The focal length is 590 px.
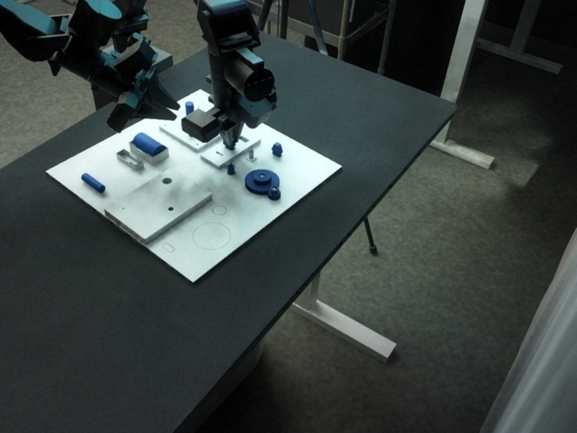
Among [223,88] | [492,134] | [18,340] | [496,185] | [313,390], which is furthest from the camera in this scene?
[492,134]

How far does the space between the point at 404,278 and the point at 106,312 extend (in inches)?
54.66

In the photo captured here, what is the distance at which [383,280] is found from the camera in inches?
81.27

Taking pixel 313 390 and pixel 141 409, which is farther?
pixel 313 390

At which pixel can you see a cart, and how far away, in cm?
(343, 41), 223.9 cm

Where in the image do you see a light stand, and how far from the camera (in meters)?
[312, 11], 1.675 meters

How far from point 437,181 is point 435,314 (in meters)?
0.694

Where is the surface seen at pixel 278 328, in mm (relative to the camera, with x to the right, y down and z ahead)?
(-33, 358, 1898)

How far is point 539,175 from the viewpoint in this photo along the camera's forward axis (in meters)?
2.528

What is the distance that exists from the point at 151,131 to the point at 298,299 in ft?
2.993

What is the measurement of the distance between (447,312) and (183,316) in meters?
1.319

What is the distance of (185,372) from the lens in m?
0.796

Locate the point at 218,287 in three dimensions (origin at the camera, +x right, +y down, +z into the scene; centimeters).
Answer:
(-10.6, 10.8, 90.4)

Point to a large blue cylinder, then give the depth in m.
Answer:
(143,145), 1.091 m

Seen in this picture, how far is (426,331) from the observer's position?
1919 millimetres

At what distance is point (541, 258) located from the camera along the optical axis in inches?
85.72

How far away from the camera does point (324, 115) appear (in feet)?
4.100

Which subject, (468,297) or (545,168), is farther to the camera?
(545,168)

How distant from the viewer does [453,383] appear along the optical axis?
178.6 centimetres

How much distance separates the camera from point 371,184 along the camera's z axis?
109.6cm
